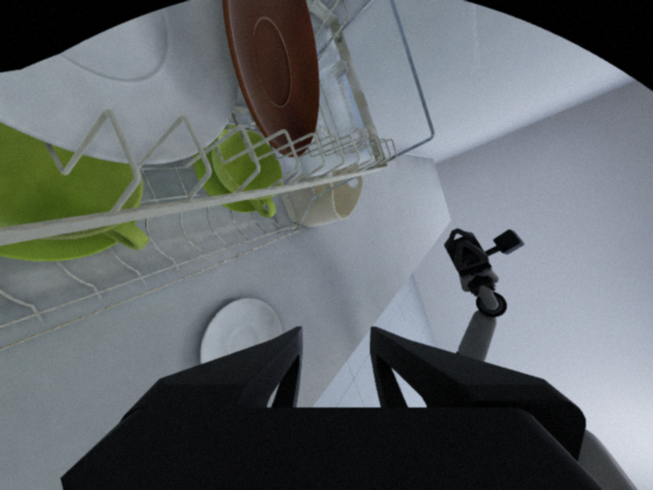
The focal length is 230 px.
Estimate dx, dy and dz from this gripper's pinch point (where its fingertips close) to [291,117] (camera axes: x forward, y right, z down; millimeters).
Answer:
(123, -42, -181)

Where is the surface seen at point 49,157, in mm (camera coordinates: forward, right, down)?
(206, -248, -78)

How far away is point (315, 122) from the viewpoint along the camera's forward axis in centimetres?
27.1

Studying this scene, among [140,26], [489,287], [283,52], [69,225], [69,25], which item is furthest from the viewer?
[489,287]

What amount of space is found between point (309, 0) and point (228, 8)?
18.8 centimetres

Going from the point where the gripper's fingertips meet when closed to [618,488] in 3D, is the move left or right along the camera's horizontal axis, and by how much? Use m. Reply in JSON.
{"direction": "right", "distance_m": 0.351}

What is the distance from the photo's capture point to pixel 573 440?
0.041m

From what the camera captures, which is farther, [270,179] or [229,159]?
[270,179]

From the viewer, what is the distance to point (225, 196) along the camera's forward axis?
123mm

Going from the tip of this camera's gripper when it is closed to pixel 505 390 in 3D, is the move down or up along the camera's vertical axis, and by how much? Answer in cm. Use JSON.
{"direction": "up", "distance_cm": 2.1}

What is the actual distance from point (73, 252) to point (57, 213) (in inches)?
1.43

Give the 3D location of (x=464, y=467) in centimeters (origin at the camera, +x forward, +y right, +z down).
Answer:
(3.1, 1.8, 3.0)

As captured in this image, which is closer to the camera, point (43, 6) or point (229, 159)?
point (43, 6)

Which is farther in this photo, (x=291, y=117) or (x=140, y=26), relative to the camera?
(x=291, y=117)

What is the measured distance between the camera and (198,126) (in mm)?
161

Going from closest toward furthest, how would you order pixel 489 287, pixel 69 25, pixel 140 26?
pixel 69 25
pixel 140 26
pixel 489 287

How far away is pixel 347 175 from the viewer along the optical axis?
0.231 meters

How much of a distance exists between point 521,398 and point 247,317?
386mm

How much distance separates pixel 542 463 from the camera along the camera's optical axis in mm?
30

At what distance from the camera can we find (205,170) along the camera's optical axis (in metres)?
0.326

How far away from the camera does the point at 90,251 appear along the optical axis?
0.217 meters

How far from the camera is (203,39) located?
0.157 m

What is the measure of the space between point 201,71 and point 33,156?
17.6 centimetres

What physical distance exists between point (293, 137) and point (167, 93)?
0.381ft

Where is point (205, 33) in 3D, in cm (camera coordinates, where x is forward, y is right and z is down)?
(15.7, -8.3, -14.4)

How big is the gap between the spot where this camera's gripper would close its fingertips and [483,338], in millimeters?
623

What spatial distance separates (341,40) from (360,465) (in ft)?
1.337
